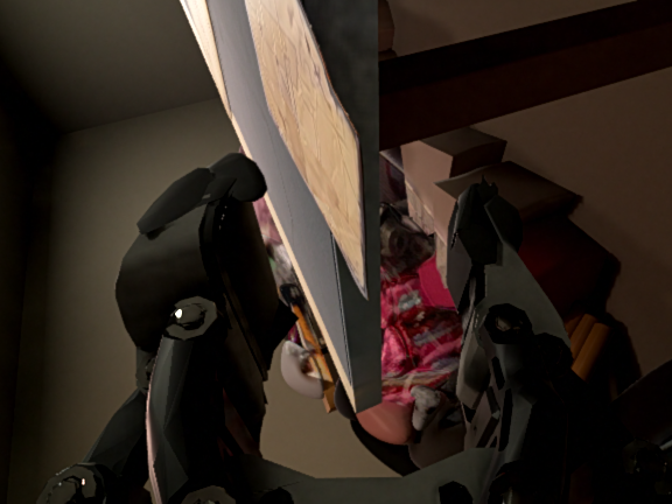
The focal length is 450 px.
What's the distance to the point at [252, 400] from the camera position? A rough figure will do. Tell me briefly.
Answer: About 10 cm.
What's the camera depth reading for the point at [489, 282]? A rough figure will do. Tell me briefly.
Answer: 10 cm, roughly.
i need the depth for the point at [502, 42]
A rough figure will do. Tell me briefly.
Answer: Roughly 43 cm from the viewpoint.
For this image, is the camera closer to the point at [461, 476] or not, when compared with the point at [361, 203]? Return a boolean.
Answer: True
